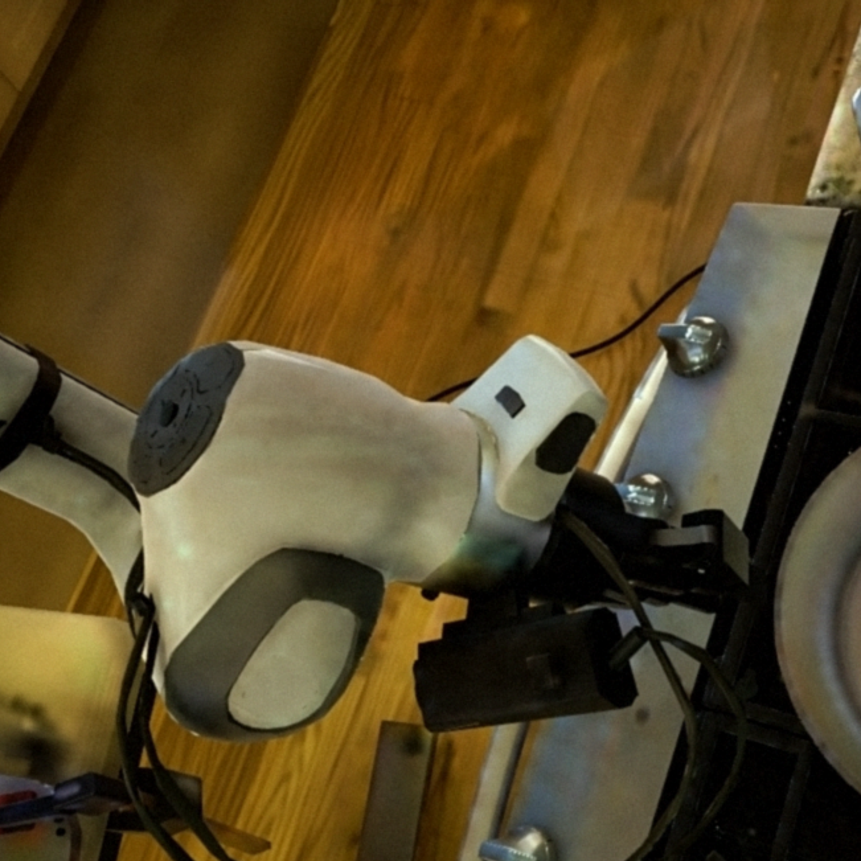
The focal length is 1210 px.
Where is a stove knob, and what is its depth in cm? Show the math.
Pixel: (692, 339)
Edge pixels: (666, 353), (728, 341)
Apparent size = sqrt((728 - 666)**2 + (353 - 341)**2) = 63 px
True size ~ 4.4 cm
Depth = focal length * true size / apparent size = 1210 * 4.4 / 63 = 84.5 cm
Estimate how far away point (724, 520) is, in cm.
61.0
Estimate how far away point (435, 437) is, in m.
0.536
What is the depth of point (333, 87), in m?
2.183
